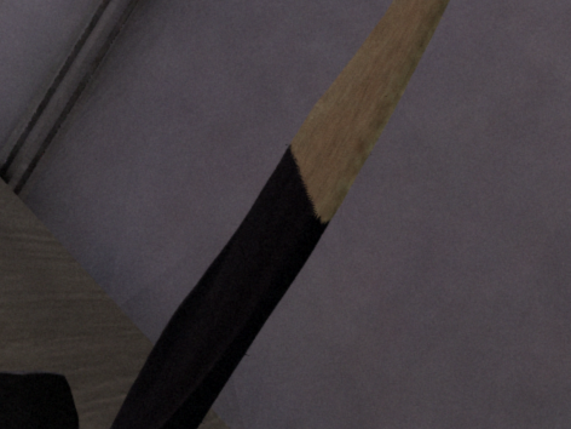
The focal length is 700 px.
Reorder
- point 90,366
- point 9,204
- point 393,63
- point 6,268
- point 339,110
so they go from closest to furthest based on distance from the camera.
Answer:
point 393,63 → point 339,110 → point 90,366 → point 6,268 → point 9,204

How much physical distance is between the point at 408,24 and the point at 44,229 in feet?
1.773

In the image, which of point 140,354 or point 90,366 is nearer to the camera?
point 90,366

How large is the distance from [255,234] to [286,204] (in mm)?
17

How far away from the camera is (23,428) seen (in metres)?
0.087

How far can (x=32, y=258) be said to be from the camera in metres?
0.543

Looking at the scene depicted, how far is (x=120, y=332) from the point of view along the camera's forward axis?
52.6 cm

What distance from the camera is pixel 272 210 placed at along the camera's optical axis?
14.2 cm

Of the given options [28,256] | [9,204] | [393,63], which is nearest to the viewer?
[393,63]

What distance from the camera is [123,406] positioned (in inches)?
6.81

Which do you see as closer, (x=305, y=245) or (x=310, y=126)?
(x=305, y=245)

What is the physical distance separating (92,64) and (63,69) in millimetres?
27

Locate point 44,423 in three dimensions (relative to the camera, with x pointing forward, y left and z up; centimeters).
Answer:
(9.3, 3.2, -2.8)

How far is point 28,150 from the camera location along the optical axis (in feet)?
2.201

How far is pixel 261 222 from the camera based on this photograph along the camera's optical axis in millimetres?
147

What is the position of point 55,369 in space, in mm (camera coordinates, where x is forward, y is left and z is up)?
(439, 143, -96)

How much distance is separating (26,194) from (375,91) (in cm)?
65.2

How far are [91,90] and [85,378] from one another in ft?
1.063

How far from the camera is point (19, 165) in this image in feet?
2.212

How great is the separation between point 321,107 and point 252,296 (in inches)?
2.10

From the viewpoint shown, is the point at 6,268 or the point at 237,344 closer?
the point at 237,344

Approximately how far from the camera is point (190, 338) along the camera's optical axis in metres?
0.153

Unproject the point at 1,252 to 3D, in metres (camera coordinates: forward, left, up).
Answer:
(0.523, 0.207, -0.028)
